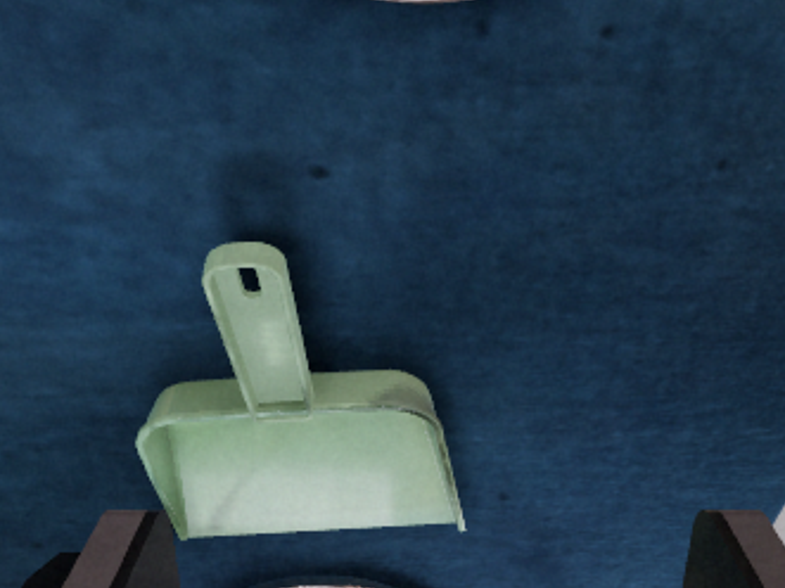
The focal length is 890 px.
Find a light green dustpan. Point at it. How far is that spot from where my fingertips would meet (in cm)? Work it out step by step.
Where the fingertips would meet: pixel (431, 570), depth ≈ 11.4 cm
Light green dustpan: pixel (380, 423), depth ≈ 35.0 cm
Ahead = object depth - fingertip depth = 35.0 - 11.4 = 23.6 cm
Right of the fingertips ≈ -1.4 cm
Down from the fingertips ≈ -1.1 cm
Total distance = sqrt(ahead^2 + right^2 + down^2) = sqrt(23.6^2 + (-1.4)^2 + (-1.1)^2) = 23.7 cm
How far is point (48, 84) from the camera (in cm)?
24.2
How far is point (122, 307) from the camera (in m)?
0.303
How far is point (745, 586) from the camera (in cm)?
9.5
